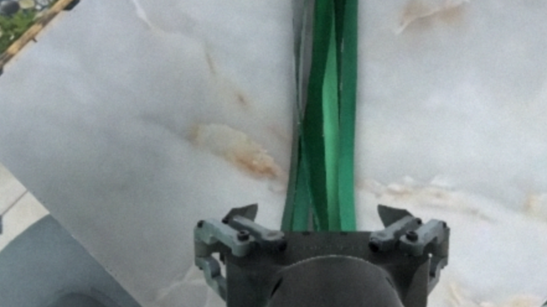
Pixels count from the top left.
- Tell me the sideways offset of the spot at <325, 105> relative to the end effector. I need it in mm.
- right: 11 millimeters
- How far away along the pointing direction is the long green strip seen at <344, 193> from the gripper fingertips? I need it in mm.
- 38 millimeters
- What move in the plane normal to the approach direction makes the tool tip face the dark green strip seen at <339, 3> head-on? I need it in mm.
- right: 26 millimeters and up: 200 millimeters
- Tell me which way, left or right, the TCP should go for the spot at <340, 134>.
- right
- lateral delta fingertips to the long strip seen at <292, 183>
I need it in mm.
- left: 25 millimeters
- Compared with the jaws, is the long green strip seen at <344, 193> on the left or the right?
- right
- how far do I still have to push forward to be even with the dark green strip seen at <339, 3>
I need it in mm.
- 59 millimeters
